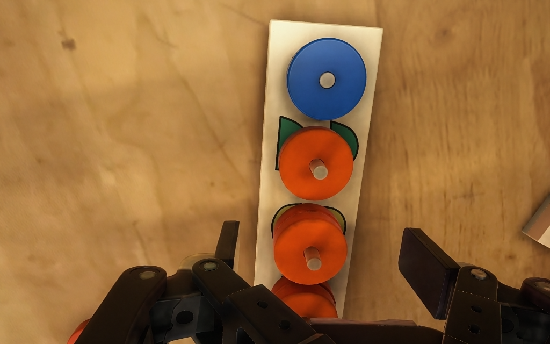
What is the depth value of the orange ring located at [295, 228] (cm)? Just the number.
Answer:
16.9
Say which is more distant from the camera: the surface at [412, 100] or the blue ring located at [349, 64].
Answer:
surface at [412, 100]
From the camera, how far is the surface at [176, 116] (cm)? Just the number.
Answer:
18.4
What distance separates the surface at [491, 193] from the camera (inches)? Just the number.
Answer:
8.1
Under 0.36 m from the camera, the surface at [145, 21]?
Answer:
yep
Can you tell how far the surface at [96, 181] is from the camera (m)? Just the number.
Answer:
0.192
